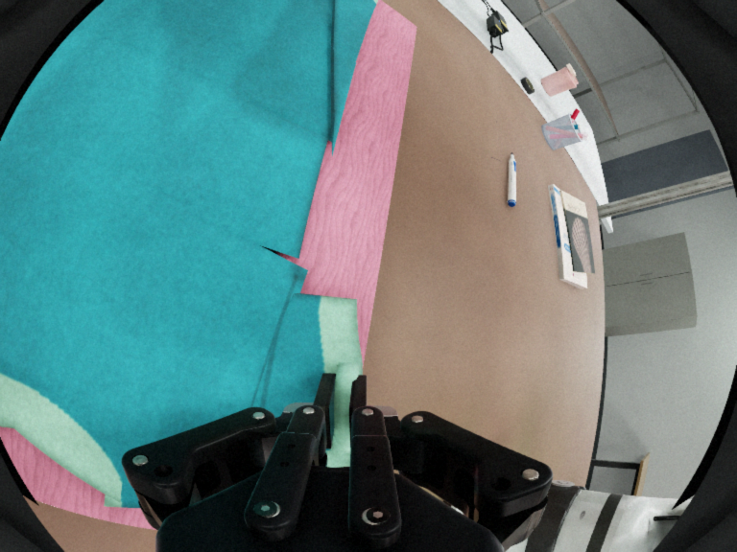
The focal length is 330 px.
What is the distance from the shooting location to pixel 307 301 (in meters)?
0.175

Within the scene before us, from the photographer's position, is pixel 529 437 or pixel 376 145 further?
pixel 529 437

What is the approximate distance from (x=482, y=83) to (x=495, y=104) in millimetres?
55

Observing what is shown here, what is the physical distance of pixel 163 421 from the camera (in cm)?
12.2

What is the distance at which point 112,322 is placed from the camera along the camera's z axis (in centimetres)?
11.6

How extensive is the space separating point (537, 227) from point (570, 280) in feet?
0.551

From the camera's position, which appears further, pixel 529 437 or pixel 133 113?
pixel 529 437

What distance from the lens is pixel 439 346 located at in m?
0.381

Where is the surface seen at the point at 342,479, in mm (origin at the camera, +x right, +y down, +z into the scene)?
(-7, 57, 79)

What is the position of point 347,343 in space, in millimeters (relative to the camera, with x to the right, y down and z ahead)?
(-11, 36, 173)

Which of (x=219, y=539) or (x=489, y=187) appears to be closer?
(x=219, y=539)

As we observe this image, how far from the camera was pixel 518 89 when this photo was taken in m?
0.747

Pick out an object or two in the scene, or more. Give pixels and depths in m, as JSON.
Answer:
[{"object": "pink container", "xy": [564, 79], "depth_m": 0.877}, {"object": "grey pen cup", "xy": [558, 137], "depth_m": 0.753}, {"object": "white book", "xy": [563, 255], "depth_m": 0.659}]

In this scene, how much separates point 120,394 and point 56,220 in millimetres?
87

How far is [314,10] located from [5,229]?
27.5cm

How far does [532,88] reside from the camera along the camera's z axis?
804 millimetres

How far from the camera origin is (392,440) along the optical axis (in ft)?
0.349

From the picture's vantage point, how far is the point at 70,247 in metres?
0.106
